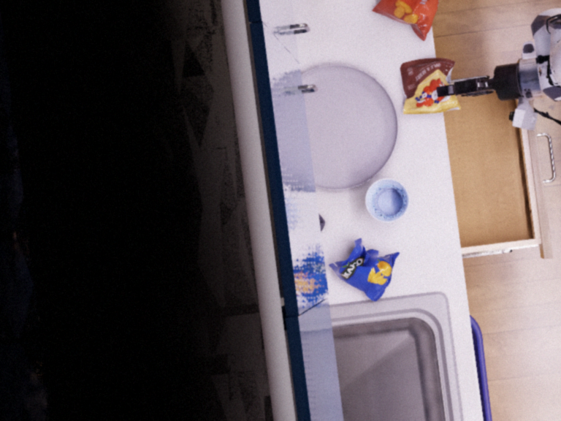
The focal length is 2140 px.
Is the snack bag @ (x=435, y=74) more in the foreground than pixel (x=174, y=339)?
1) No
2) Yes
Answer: 1
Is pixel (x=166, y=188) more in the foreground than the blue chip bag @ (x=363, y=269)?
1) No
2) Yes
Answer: 2
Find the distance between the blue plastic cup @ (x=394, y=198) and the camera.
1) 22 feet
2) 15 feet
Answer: 2
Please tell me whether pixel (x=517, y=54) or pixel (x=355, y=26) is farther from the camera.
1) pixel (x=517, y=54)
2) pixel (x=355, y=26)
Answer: 1
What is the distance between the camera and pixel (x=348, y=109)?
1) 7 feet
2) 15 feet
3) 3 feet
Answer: 2
